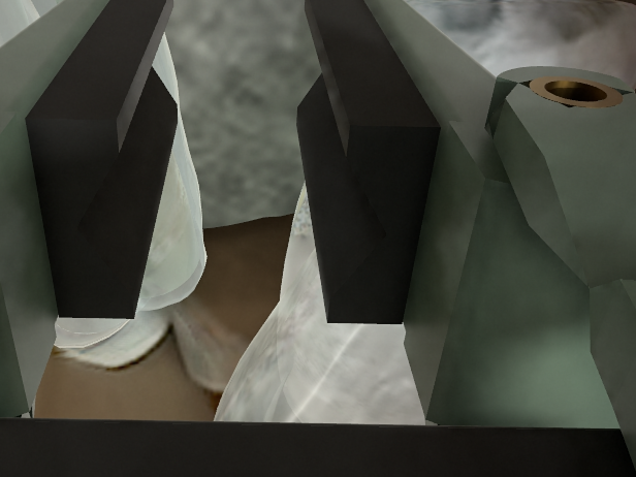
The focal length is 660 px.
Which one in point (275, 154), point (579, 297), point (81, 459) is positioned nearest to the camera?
point (81, 459)

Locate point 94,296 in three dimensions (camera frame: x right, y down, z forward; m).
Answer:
(-0.022, 0.006, 0.062)

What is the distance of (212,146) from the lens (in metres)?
0.300

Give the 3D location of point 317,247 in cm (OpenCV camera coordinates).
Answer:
(0.0, 0.1, 7.6)

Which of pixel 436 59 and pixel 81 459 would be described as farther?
pixel 436 59

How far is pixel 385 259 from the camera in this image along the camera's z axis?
0.063 metres

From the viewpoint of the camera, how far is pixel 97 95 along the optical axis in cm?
5.7

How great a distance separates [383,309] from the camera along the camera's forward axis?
0.066 meters

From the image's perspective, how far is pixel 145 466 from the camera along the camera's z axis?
24mm

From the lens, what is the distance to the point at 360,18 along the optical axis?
0.083 m

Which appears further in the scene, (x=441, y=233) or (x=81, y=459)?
(x=441, y=233)

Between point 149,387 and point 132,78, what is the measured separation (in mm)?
252

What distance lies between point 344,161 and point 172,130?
0.032 m

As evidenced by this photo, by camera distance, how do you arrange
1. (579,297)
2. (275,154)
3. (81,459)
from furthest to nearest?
(275,154)
(579,297)
(81,459)

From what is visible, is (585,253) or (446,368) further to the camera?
(446,368)

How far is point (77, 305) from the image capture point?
2.46 inches

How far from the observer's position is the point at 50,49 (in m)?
0.064

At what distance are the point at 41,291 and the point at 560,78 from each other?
0.046 meters

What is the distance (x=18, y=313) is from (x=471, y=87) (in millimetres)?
44

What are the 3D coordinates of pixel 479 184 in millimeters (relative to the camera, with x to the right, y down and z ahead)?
(11, -4, 47)

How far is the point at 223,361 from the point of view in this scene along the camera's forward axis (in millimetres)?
299

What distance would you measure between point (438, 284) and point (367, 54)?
2.8 cm

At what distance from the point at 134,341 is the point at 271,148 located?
0.368 feet
